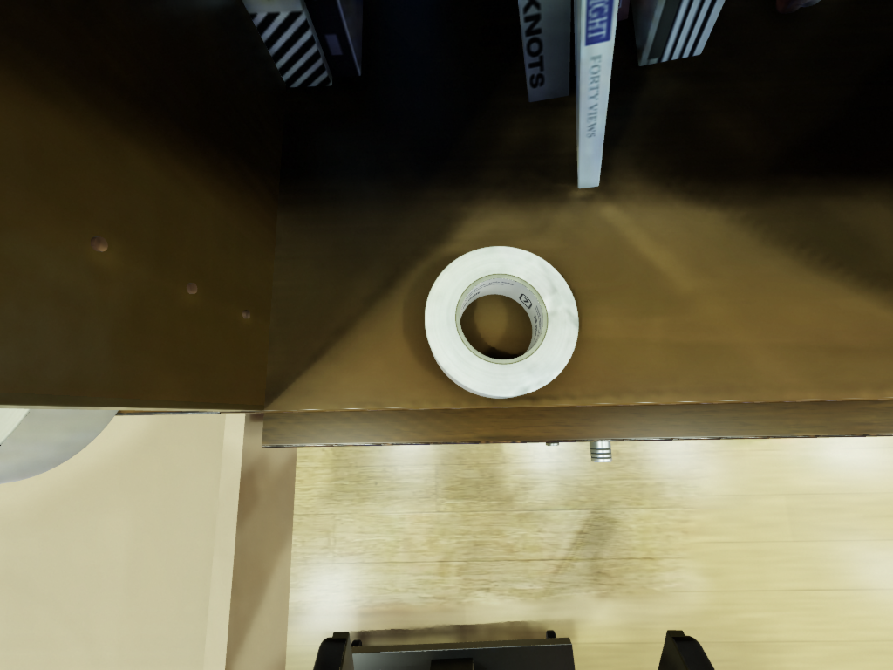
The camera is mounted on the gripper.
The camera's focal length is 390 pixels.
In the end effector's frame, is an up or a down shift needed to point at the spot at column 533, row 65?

up

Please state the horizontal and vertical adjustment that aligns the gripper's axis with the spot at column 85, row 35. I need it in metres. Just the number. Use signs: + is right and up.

(-0.097, +0.149)

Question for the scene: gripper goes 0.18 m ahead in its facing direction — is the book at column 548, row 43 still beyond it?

No.

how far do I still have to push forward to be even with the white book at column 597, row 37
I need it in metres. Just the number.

0.046

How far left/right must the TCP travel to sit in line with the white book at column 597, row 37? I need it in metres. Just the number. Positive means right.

+0.027

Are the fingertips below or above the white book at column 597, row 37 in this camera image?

Below.

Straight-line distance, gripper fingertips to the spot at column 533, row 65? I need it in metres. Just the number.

0.209

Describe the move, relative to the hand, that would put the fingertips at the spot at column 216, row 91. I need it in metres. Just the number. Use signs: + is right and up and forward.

(-0.096, +0.152, +0.075)

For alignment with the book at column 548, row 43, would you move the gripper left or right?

right

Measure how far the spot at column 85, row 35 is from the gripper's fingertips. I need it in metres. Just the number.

0.179

